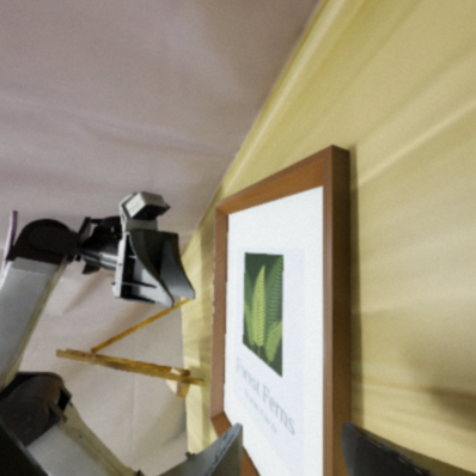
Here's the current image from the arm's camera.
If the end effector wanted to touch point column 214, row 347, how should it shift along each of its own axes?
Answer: 0.091 metres to the left; 0.131 metres down; 0.215 metres forward
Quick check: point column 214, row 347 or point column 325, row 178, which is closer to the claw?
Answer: point column 325, row 178
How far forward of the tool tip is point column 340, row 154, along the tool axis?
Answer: 0.079 metres
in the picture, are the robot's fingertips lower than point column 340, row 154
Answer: yes
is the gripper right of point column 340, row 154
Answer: no
